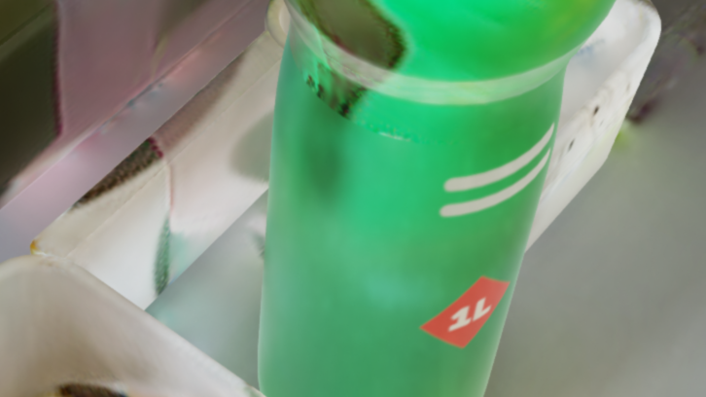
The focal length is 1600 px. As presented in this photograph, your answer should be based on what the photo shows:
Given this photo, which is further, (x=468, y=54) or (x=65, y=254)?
(x=65, y=254)

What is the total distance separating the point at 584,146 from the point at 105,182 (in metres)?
0.144

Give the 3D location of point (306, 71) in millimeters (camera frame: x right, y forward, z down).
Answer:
(-10, 333, -26)

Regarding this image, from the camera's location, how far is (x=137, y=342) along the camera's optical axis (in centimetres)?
40.8

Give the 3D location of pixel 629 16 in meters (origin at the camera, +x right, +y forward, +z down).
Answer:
(0.085, 0.493, -0.056)

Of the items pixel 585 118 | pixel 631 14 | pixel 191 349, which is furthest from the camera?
pixel 631 14

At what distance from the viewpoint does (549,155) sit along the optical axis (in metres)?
0.357

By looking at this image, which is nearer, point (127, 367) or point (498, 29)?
point (498, 29)

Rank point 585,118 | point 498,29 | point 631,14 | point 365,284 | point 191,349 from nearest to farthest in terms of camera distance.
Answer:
point 498,29, point 365,284, point 191,349, point 585,118, point 631,14

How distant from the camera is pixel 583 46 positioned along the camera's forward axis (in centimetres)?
51.2

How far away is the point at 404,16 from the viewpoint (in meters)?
0.290

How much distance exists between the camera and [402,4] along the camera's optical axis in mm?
288

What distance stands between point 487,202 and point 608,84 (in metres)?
0.132

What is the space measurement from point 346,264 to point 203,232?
12.6 cm

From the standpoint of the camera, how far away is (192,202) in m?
0.462

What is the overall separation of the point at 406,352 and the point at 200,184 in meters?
0.103

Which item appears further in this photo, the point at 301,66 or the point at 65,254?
the point at 65,254

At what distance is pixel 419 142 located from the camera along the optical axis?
12.88 inches

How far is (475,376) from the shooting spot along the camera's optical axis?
41.1 cm

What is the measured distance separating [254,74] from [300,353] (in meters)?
0.096

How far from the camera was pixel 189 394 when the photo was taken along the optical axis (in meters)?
0.408

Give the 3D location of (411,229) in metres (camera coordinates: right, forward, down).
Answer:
(0.013, 0.347, 0.007)
